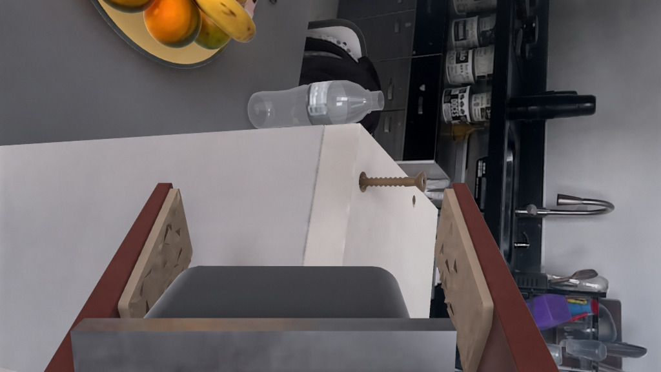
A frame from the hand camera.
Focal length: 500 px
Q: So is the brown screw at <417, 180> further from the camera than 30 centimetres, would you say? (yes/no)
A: No.
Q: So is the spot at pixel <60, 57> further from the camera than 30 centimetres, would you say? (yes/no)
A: Yes.
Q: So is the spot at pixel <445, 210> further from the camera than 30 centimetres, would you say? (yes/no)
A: No.
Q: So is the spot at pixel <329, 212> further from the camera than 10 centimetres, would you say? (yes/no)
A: Yes.
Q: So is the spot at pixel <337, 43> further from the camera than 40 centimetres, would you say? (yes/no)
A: Yes.
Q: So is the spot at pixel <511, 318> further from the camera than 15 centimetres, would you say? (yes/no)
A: No.
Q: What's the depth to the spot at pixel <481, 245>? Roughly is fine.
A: 11 centimetres.
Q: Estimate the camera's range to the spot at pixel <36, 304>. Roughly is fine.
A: 22 centimetres.
